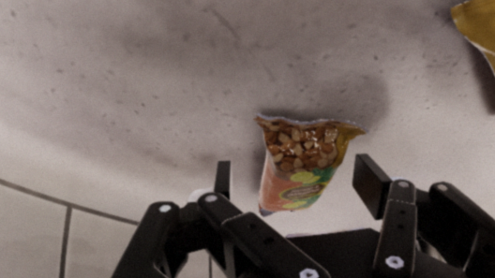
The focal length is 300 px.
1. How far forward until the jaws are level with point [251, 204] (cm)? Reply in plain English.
Measured along the approach axis, the fingertips are short of point [251, 204] by 7.7 centimeters.
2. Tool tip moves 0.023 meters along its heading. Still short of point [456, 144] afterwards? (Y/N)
N
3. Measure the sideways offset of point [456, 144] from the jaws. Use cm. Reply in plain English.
The left/right displacement of point [456, 144] relative to the tool tip is 13.0 centimeters to the right.
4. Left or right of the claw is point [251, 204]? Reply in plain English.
In this image, point [251, 204] sits on the gripper's left.
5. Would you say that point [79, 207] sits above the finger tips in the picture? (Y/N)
N.
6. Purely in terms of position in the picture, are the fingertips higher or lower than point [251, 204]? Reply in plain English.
In the picture, the fingertips appear higher than point [251, 204].
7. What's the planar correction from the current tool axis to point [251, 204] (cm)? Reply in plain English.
To center point [251, 204] on the tool axis, the gripper moves 2.0 centimeters to the left and 7.5 centimeters down.
